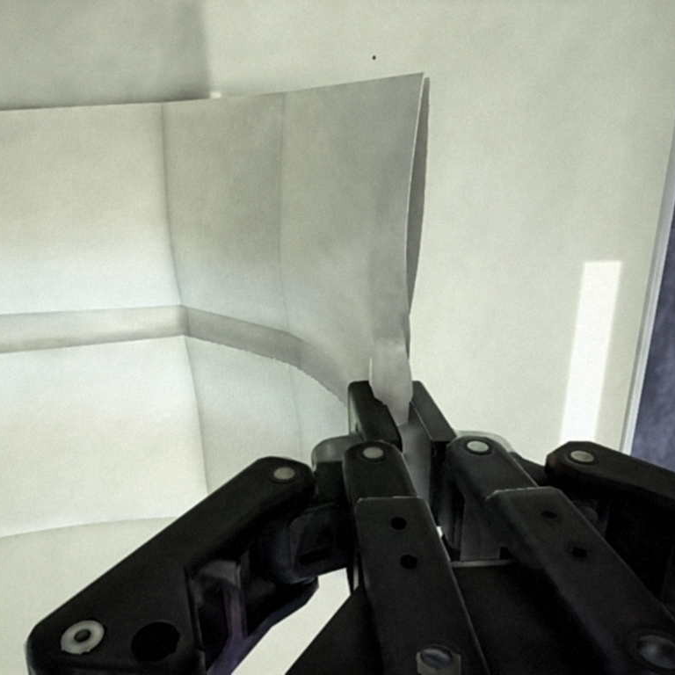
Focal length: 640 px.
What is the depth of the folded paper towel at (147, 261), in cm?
26.4
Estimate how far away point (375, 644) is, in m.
0.082
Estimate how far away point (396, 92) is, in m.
0.152
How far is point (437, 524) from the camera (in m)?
0.142
